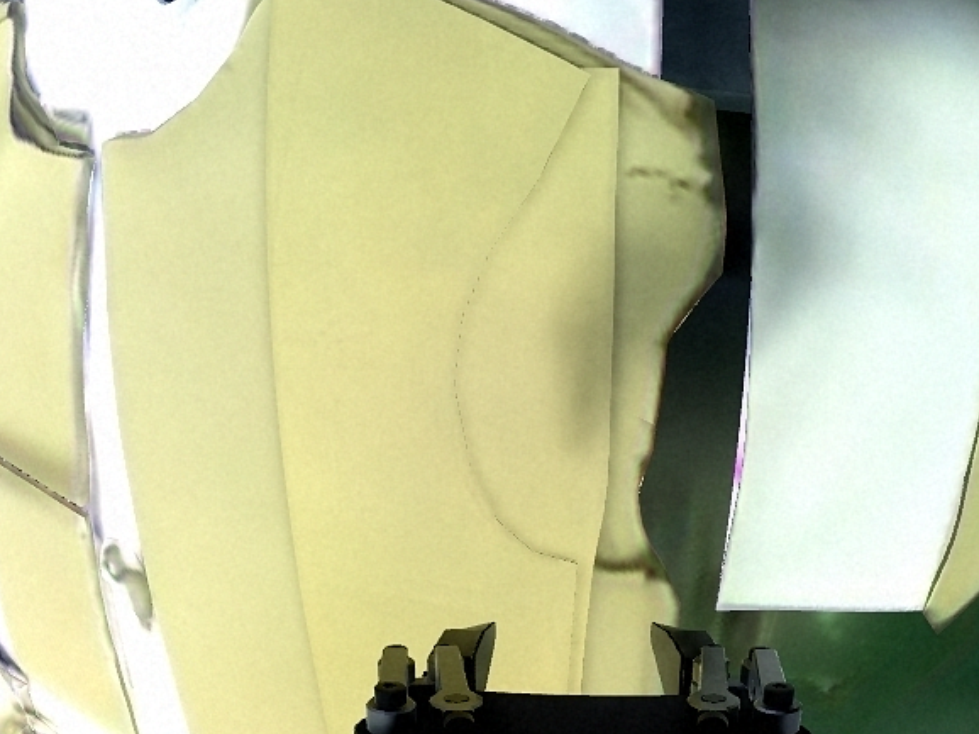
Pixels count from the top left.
- does the white flat panel at pixel (857, 494) fall within 100 millimetres of gripper tips
True or false?
- False
- Can you see if the surface at (700, 178) is left of the fingertips? True or false?
- False
- How far left/right must the TCP travel to sit in line with the surface at (636, 302) (mm)? Answer in a sentence.
- It comes to 29 millimetres to the right.
- Distance the end effector must still advance to draw level with the surface at (700, 178) (mm)? Tell me briefly.
- 21 millimetres or so.
